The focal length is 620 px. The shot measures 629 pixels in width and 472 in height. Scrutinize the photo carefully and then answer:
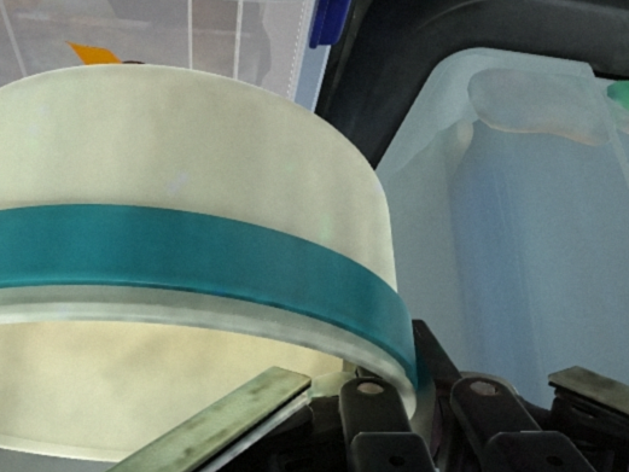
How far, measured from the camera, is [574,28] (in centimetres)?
36.5

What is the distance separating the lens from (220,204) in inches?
4.26

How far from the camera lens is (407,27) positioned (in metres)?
0.362

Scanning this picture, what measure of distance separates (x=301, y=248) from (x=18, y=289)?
0.047 metres

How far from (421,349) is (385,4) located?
28.4cm

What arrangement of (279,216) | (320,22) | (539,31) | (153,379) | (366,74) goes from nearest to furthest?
(279,216)
(153,379)
(320,22)
(539,31)
(366,74)

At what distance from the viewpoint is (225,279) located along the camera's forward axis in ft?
0.326

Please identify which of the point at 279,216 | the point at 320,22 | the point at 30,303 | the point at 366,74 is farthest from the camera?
the point at 366,74

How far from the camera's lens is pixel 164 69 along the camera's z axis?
121 millimetres

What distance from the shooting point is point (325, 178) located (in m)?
0.126

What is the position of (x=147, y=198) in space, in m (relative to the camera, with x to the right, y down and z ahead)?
(-0.028, -0.006, 0.105)

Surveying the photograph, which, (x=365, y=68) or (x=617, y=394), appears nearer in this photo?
(x=617, y=394)

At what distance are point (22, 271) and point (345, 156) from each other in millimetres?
70

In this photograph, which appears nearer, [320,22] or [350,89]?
[320,22]

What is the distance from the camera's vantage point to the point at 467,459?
0.398 ft

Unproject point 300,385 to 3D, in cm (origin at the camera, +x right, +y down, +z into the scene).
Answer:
(-0.3, 2.7, 11.2)

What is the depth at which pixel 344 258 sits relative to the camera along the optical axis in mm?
117

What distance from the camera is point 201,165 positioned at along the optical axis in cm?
11.1

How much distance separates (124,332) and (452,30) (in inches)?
10.07

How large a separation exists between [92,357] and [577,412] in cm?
14.7

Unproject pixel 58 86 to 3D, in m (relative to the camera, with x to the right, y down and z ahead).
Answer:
(-0.048, -0.028, 0.118)

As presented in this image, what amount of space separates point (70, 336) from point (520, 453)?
5.97 inches

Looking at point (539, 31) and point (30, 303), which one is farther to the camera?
point (539, 31)
